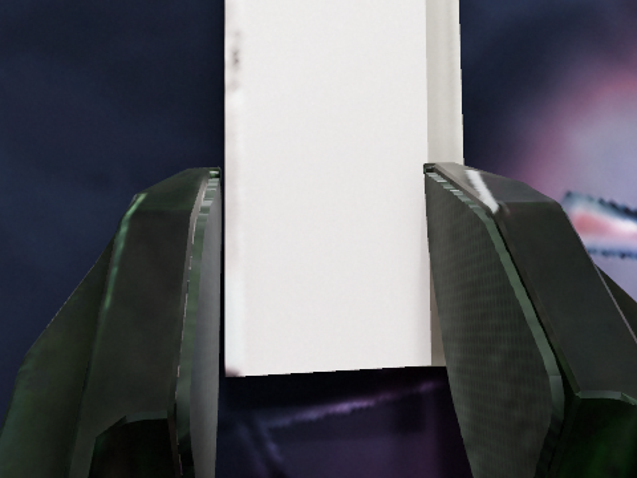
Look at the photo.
**Question:** closest to cam between the spot at (106, 292) and the spot at (451, 154)?
Options: the spot at (106, 292) | the spot at (451, 154)
**Answer:** the spot at (106, 292)

**Question:** What's the length of the vector from the long white strip at (340, 298) to the spot at (325, 331)?
**Answer:** 0.5 cm

**Question:** What's the camera depth reading for the spot at (325, 331)?
Options: 19.2 cm | 10.0 cm
**Answer:** 10.0 cm

**Question:** What is the Euclidean distance between the spot at (451, 154) and the spot at (220, 434)?
Options: 5.5 cm | 52.8 cm | 24.9 cm | 11.7 cm
**Answer:** 5.5 cm

**Question:** what is distance between the spot at (396, 157) and the spot at (339, 312)
Options: 2.3 cm | 3.3 cm
**Answer:** 2.3 cm

